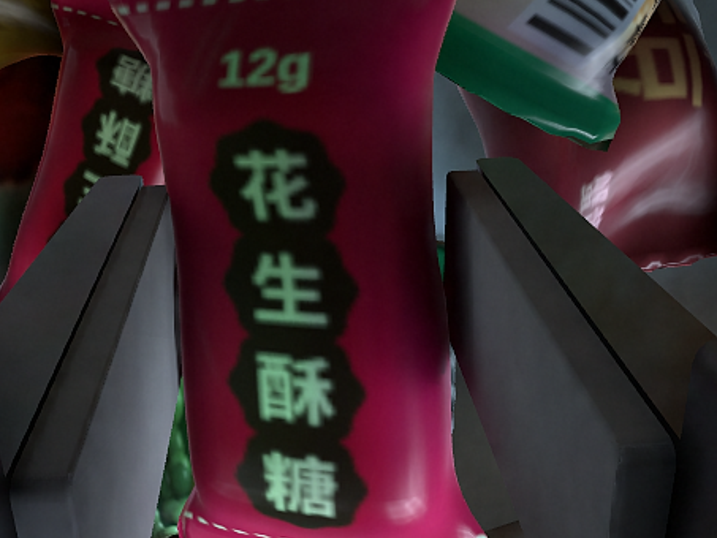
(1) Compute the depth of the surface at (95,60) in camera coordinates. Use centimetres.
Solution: It's 13.1 cm away.
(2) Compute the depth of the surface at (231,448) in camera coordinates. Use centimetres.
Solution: It's 8.0 cm away.
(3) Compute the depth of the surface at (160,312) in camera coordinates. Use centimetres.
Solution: It's 7.4 cm away.
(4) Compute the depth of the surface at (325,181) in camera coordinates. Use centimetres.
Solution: It's 7.8 cm away.
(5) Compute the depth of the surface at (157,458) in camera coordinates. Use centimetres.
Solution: It's 6.8 cm away.
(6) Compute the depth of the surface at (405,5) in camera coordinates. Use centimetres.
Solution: It's 8.3 cm away.
